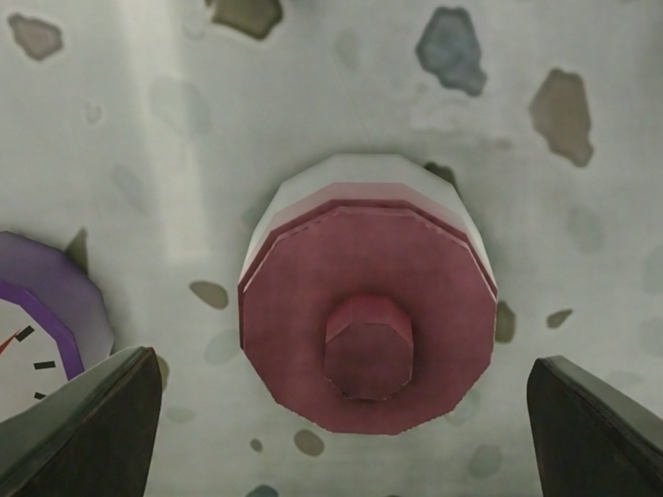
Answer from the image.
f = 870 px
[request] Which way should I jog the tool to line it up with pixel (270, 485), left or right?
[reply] left
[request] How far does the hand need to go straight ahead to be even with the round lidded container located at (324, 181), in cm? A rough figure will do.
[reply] around 4 centimeters
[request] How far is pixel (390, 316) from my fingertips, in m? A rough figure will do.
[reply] around 0.01 meters
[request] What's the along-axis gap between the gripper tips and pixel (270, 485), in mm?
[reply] around 13 millimeters
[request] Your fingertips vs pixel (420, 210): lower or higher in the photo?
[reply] lower
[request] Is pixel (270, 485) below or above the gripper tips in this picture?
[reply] below
